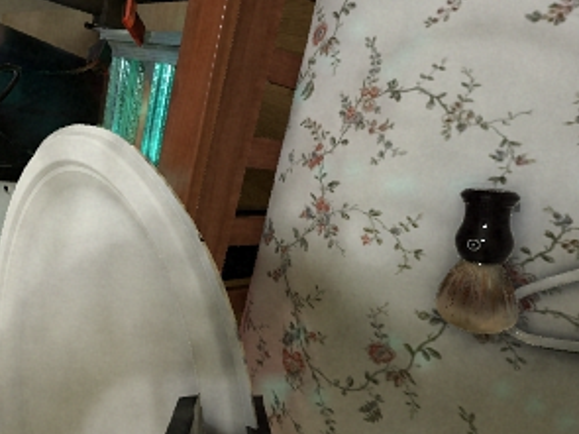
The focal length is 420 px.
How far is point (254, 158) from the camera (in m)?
0.494
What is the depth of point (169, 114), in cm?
43.6
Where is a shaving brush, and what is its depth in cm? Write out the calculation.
Position in the image: (475, 307)
Endpoints: (477, 189), (477, 333)
Span in the image = 333 - 189 = 144 px
True span ≈ 10.2 cm
Depth = focal length × true span / span in the image = 420 × 10.2 / 144 = 29.8 cm
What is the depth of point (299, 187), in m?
0.458
